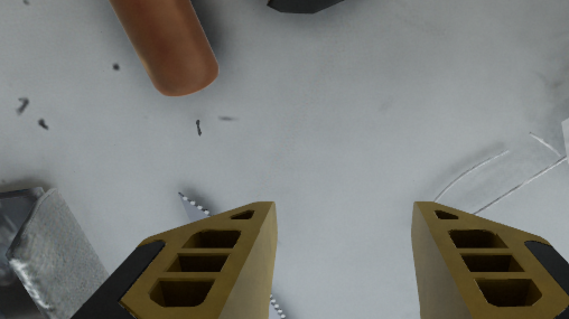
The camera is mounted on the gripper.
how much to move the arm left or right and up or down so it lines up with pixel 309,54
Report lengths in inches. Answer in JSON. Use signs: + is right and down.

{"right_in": -0.4, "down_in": -1.1}

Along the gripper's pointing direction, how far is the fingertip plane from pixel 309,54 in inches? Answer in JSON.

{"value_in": 1.8}

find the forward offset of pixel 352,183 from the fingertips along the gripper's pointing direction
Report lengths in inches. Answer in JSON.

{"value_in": 1.7}

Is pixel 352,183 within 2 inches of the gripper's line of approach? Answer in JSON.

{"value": true}

